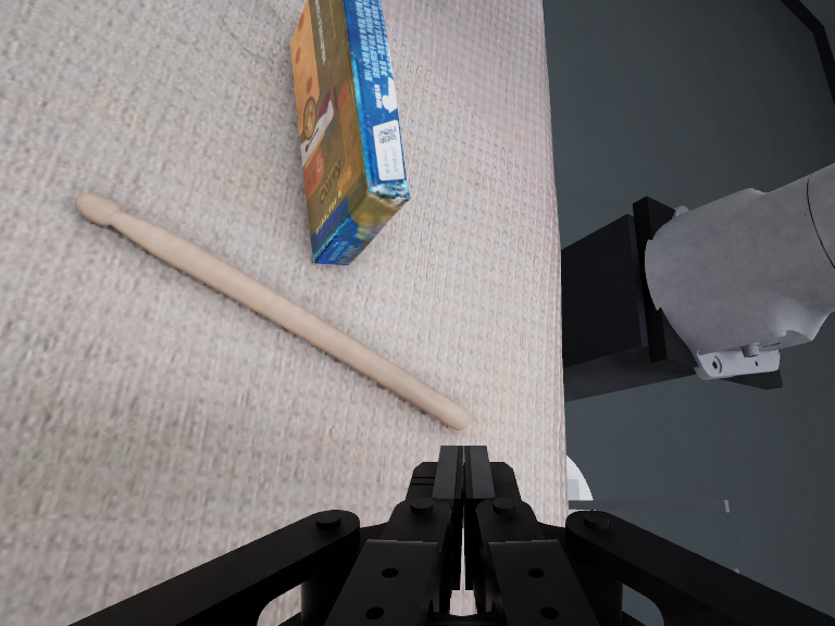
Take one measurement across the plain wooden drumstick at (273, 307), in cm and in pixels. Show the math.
Actual size ≈ 23.4 cm
Edges: (78, 195), (469, 419)
Size in the image = √((469 − 78)² + (419 − 195)²) = 451 px
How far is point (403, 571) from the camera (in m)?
0.078
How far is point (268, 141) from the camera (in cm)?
31.8
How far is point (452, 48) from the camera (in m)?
0.442
